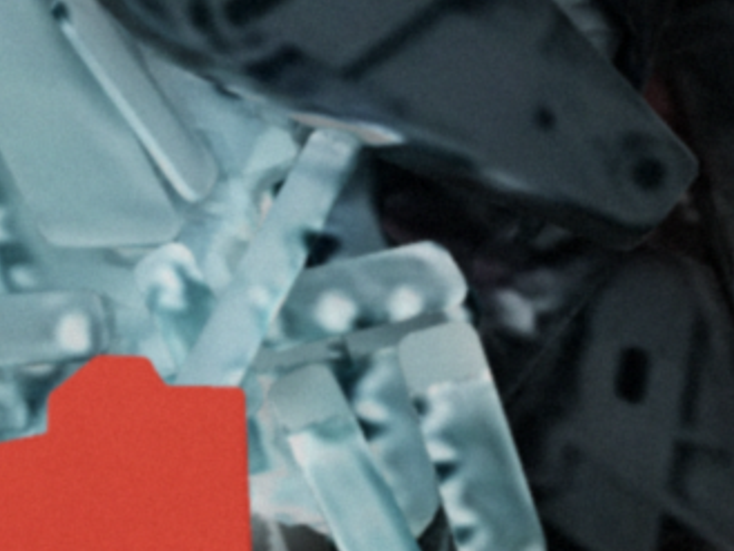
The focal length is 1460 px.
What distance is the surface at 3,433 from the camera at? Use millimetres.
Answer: 227 mm
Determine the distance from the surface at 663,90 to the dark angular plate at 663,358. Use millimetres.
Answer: 59 mm
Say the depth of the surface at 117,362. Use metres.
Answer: 0.130 m
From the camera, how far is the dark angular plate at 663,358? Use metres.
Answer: 0.235 m
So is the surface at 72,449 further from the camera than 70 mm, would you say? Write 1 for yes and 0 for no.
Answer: 1
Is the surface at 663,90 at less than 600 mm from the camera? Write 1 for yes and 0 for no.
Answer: 1
